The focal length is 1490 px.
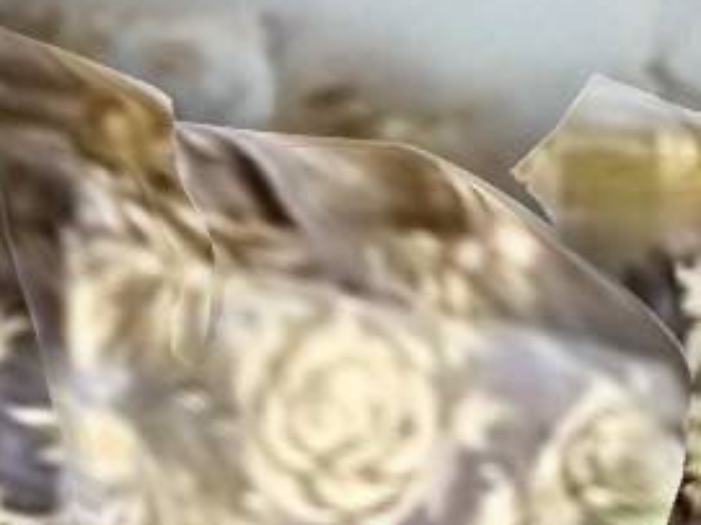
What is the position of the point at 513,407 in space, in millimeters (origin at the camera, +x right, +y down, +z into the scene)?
(18, 16, 169)

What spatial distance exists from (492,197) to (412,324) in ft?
0.074

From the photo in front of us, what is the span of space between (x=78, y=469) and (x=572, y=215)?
6.8 cm

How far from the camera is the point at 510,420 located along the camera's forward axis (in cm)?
16.9

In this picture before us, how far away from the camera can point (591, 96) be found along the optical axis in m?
0.187

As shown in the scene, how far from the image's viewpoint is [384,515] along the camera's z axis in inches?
6.82

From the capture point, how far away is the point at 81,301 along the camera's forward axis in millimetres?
176

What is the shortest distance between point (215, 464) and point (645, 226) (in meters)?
0.060

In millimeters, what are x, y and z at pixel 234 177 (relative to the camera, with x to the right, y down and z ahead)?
(-14, -11, 184)

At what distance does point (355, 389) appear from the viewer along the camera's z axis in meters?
0.172

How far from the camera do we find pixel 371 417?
0.172m

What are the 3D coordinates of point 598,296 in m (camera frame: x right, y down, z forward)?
(0.028, 0.004, 0.172)

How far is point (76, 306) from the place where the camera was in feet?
0.579

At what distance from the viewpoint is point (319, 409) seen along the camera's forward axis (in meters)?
0.174

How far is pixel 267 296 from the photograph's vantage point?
0.572 feet
